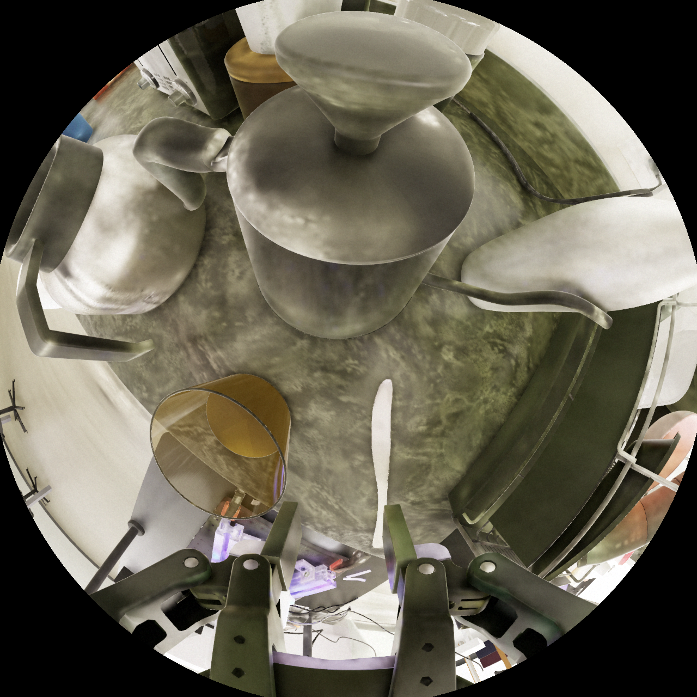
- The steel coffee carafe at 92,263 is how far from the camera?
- 9.2 cm.
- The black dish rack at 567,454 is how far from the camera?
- 14.8 cm.
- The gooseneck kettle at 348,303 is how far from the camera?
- 10.5 cm.
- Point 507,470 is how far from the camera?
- 24.7 cm.
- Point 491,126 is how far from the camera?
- 20.6 cm.
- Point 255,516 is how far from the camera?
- 14.5 cm.
